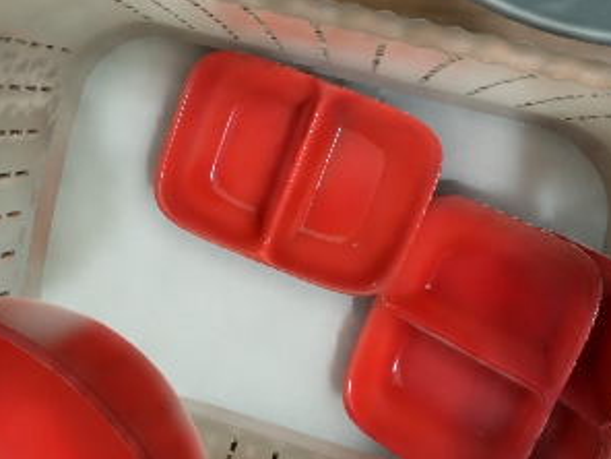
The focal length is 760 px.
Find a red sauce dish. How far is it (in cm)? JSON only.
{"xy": [457, 387], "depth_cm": 25.2}
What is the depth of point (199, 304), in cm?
27.6
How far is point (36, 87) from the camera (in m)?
0.253
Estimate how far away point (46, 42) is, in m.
0.240
